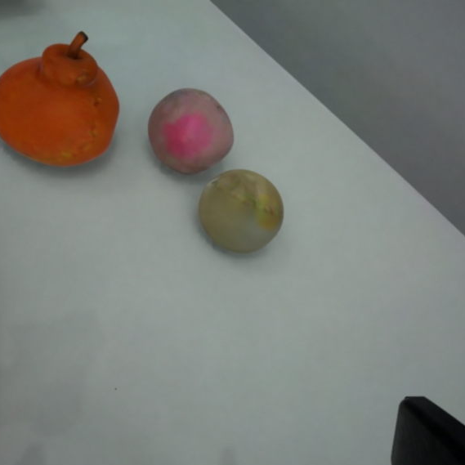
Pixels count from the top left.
Hey, is the hand aimed at the pink round food at <199, 143> to within about 3 centimeters? Write 1 for yes and 0 for no.
0

you're the gripper. is the orange less than 10 centimeters from your fingertips? Write 1 for yes and 0 for no.
0

Robot hand: nearer to point <20, 86> or to the round tan food at <239, 196>?
the round tan food at <239, 196>

